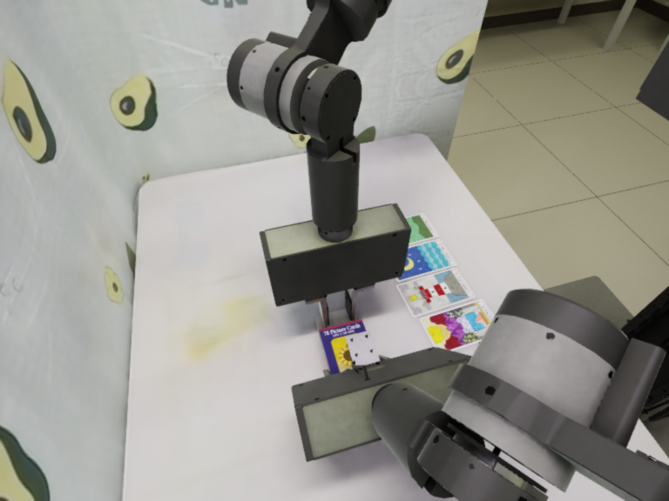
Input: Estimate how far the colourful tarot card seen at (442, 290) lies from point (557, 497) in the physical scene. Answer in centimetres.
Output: Estimated: 27.3 centimeters.
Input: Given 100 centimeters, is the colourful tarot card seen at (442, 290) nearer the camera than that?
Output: Yes
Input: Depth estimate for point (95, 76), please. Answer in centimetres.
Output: 57.7 centimeters, roughly.
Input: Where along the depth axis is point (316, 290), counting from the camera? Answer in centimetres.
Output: 45.1 centimeters.
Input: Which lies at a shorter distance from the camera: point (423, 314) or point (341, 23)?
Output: point (341, 23)
